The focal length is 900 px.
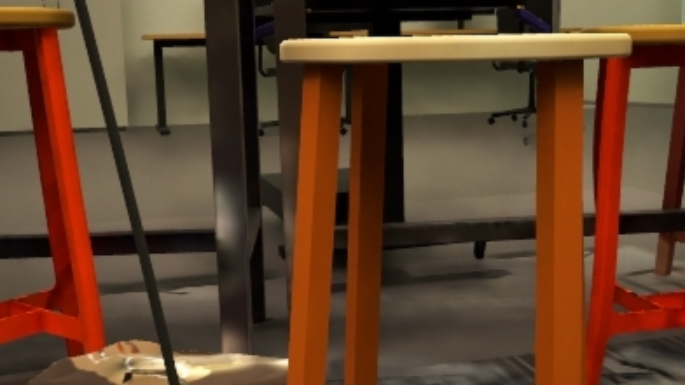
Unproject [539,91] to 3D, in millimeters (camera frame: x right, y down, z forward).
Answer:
(171, -87, 781)

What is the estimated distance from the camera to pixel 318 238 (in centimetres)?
82.2

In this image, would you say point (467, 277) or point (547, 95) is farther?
point (467, 277)

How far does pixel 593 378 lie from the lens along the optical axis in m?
1.52

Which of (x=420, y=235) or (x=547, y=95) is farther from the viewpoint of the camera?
(x=420, y=235)

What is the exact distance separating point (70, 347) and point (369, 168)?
977 millimetres

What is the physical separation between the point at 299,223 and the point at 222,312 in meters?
0.70

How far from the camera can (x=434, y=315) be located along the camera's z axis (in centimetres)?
209.2

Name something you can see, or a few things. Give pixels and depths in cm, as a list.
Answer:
- stool [661, 48]: 148.0 cm

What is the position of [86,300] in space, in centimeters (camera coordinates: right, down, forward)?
(-42.0, 17.6, 148.5)

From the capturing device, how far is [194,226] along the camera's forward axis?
10.562 ft

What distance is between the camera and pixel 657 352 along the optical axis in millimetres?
1806

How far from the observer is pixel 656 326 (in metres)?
1.54

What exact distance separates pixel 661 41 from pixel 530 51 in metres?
0.76

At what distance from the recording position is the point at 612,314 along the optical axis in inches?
59.83

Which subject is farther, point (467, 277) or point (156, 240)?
point (467, 277)

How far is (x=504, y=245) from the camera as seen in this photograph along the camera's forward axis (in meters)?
2.80

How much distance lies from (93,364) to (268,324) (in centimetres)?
75.6
